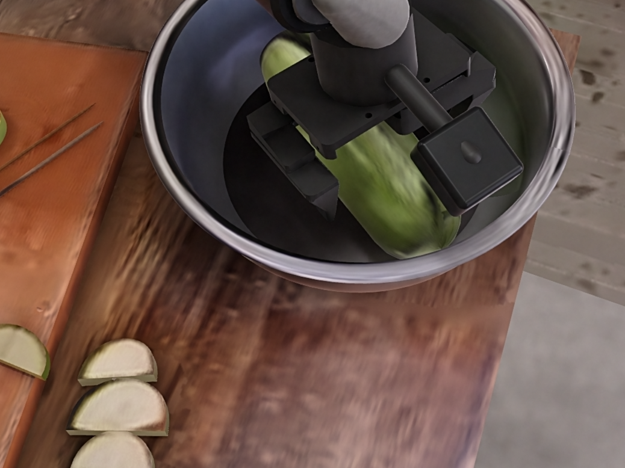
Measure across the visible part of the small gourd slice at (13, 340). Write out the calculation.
True span: about 2.3 cm
Edge pixels: (4, 363), (20, 326)
Apparent span = sqrt((20 - 4)^2 + (363 - 326)^2) = 40 px
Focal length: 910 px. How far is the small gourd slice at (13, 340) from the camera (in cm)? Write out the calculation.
Depth = focal length * true span / apparent span = 910 * 2.3 / 40 = 52.3 cm
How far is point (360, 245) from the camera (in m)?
0.599
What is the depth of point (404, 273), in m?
0.496
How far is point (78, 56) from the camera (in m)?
0.656
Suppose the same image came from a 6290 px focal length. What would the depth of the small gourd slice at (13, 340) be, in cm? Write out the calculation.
Depth = focal length * true span / apparent span = 6290 * 2.3 / 40 = 361.7 cm
